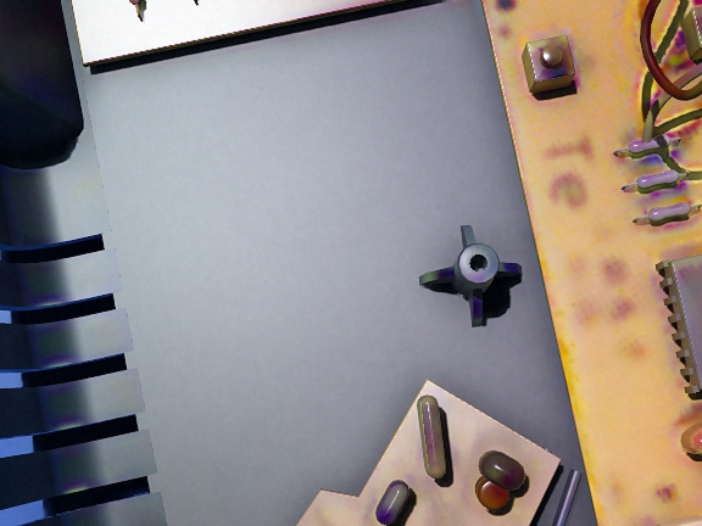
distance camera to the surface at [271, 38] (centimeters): 17
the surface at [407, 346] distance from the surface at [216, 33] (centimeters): 5
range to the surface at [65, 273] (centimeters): 16
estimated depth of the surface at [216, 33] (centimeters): 16
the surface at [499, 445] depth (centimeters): 15
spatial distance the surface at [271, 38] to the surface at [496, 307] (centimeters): 5
